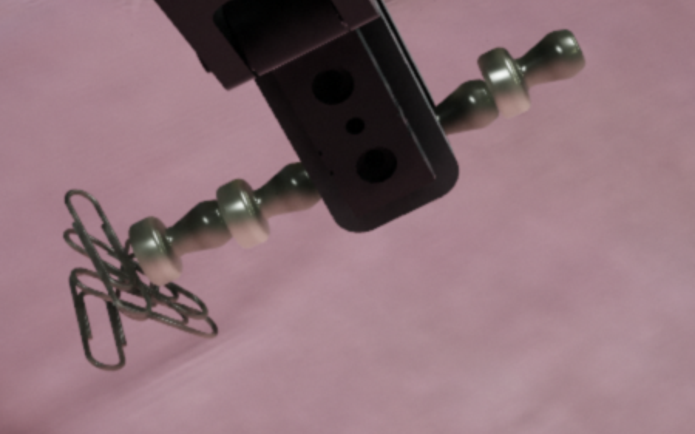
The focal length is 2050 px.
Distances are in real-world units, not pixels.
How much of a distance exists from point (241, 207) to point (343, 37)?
0.044 metres

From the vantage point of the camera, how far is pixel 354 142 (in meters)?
0.318

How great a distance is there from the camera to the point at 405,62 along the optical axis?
320 millimetres

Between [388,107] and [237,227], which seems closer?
[388,107]

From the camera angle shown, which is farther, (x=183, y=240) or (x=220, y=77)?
(x=183, y=240)

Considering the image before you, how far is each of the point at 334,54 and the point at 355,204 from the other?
2.7 cm

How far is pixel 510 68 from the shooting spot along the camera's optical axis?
0.334m

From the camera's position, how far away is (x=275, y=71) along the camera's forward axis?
0.308 m

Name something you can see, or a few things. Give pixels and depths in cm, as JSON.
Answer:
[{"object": "small metal paper clip", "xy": [102, 274], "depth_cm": 34.1}, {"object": "dark segmented rod", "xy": [200, 226], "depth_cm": 34.1}]

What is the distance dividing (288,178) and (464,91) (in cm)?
3.2

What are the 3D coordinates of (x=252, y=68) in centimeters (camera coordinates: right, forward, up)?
(-1.3, 29.1, 2.1)

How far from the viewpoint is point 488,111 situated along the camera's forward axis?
0.336 meters

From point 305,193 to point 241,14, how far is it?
5.9 centimetres

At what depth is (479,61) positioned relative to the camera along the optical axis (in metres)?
0.337

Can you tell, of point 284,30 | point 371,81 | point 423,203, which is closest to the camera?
point 284,30

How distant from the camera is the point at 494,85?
333 mm

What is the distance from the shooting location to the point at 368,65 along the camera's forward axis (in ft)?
1.020

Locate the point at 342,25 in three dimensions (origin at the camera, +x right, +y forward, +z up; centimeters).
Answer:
(-0.1, 28.7, 2.7)
